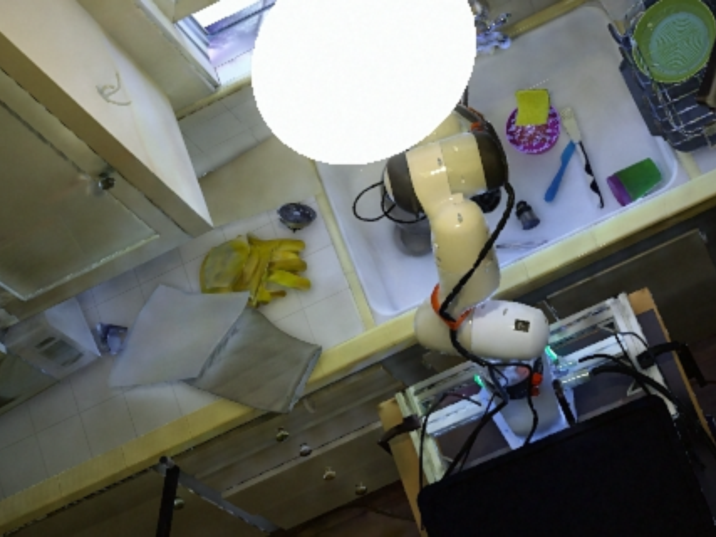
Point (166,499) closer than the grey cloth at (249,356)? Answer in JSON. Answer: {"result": true}
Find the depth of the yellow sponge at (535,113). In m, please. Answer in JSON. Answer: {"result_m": 4.18}
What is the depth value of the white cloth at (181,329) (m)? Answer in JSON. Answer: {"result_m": 4.12}
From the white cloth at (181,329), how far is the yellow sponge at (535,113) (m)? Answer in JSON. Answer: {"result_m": 0.90}
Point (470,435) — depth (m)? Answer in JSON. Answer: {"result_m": 3.71}
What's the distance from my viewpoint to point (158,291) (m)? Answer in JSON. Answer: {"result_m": 4.19}
